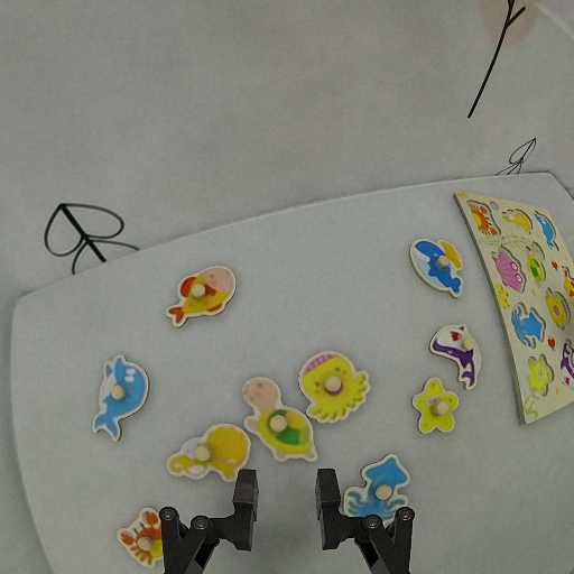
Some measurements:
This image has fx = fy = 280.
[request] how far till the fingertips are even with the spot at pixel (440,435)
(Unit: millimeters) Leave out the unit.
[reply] 77
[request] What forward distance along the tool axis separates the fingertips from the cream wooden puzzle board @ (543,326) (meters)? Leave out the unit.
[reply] 0.141
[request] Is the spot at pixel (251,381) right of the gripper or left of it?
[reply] left
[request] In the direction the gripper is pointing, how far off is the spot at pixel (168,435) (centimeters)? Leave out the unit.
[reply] 7.6
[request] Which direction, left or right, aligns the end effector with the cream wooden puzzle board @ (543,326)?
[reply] right
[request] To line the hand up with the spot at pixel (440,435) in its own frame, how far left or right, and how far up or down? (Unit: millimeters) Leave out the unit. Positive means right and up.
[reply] [131, -70]
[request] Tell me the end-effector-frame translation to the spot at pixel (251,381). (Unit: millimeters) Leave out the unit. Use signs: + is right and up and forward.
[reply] [-27, -24, 109]
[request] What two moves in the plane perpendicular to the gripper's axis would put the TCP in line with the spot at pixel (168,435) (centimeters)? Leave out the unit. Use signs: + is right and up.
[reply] [-9.4, -6.1]
